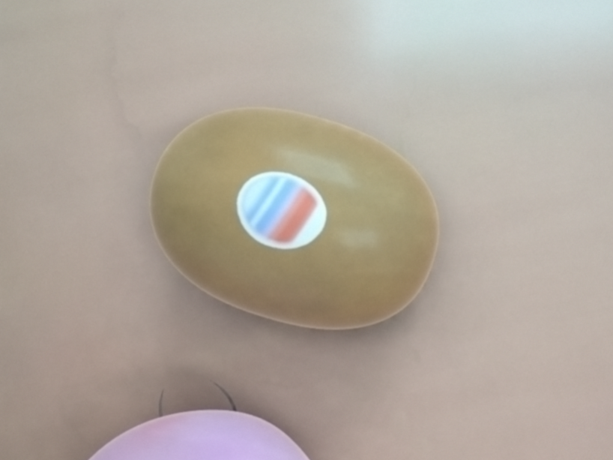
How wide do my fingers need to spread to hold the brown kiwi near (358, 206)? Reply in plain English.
It's about 7.2 cm across.

